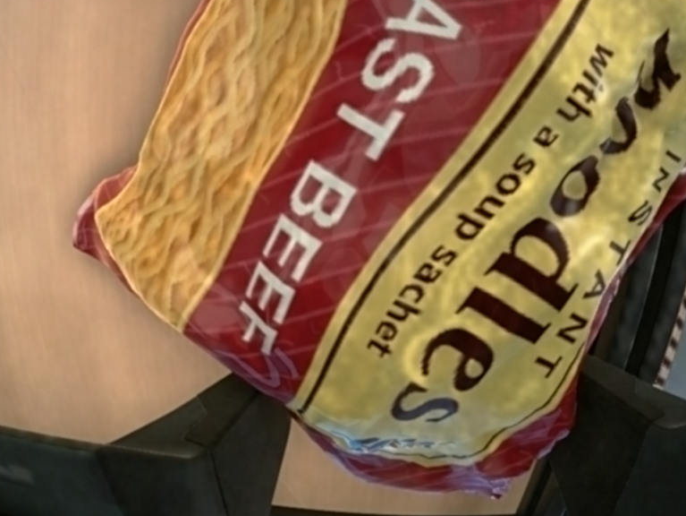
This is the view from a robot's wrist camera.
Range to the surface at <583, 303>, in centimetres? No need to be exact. 6 centimetres
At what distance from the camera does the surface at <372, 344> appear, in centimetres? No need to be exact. 6 centimetres
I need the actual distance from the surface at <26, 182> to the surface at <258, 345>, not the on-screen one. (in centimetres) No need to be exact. 10 centimetres
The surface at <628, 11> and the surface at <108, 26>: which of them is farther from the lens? The surface at <108, 26>
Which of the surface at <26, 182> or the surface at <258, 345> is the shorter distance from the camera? The surface at <258, 345>
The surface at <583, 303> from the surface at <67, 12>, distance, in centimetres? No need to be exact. 14 centimetres
